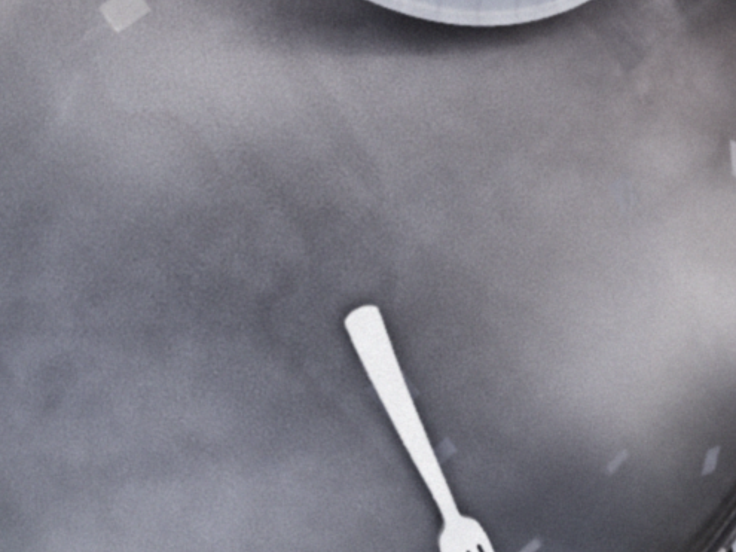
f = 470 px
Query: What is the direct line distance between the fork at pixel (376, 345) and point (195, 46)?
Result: about 15.4 cm
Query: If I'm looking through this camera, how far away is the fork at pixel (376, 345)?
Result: about 20.3 cm
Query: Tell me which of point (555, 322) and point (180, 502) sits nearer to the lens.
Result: point (180, 502)
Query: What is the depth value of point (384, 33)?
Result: about 20.1 cm
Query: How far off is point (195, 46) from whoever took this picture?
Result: about 18.2 cm
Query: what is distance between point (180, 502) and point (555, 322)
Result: about 20.5 cm
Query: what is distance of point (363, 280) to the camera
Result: about 20.5 cm
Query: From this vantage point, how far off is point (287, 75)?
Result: about 19.2 cm
